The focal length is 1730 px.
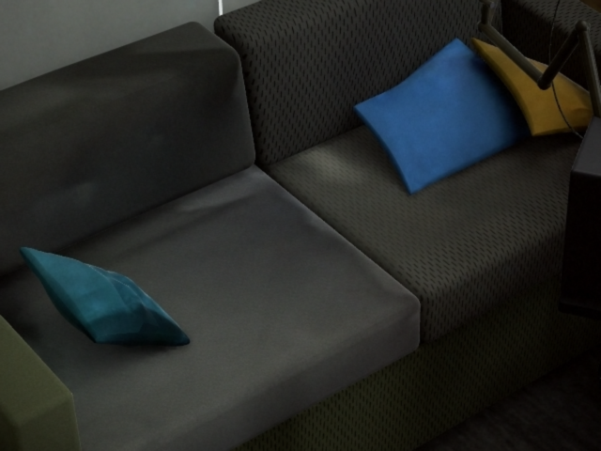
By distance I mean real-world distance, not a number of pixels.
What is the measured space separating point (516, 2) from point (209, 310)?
1042 mm

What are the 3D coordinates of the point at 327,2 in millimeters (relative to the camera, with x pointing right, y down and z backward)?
(55, -456, -3537)

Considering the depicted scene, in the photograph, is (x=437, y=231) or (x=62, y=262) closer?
(x=62, y=262)

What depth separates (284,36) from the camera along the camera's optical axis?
11.378ft

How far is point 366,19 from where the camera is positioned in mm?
3572

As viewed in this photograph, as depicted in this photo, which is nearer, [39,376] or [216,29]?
[39,376]

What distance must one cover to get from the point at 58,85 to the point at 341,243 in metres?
0.629

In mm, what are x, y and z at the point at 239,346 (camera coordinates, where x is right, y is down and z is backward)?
(-111, 222, -3179)

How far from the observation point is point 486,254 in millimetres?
3358

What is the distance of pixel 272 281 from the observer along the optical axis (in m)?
3.319

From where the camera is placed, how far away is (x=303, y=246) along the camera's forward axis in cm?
339.9

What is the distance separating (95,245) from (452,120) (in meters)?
0.780

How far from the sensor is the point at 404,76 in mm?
3685

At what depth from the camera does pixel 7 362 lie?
2864 millimetres

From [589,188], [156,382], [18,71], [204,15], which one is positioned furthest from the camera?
[204,15]

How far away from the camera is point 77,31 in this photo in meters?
3.394

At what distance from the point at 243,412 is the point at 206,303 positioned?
0.853 feet
